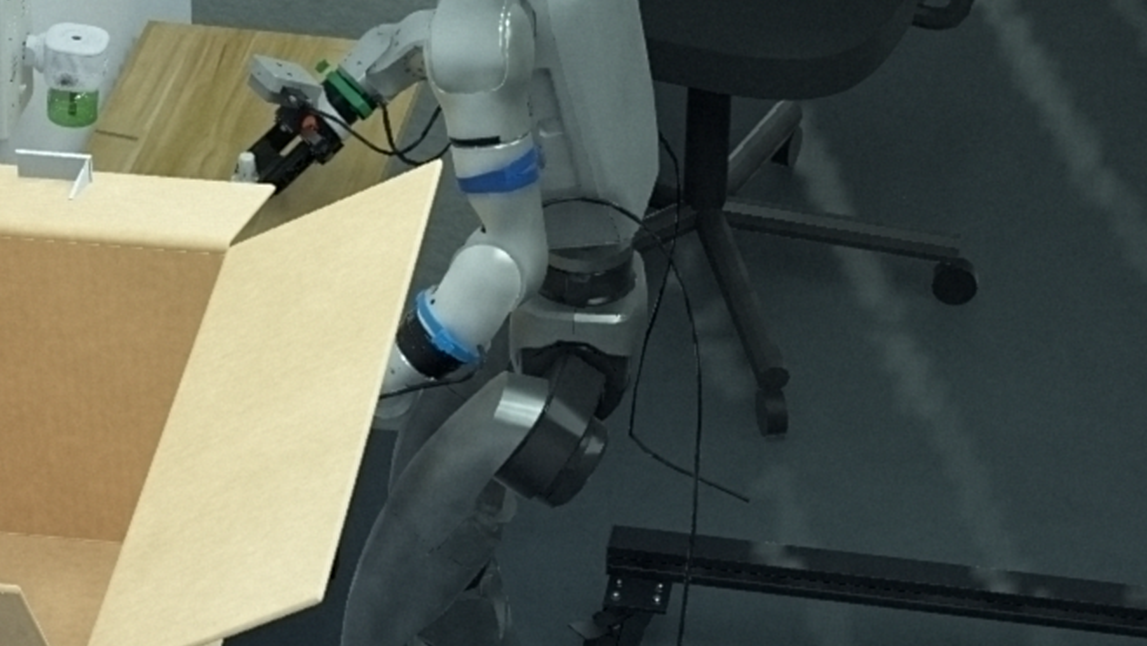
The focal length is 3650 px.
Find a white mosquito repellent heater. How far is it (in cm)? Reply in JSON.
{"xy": [70, 65], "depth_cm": 316.0}
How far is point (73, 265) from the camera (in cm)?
159.1
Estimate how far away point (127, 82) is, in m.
3.63
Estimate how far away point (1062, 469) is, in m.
4.21
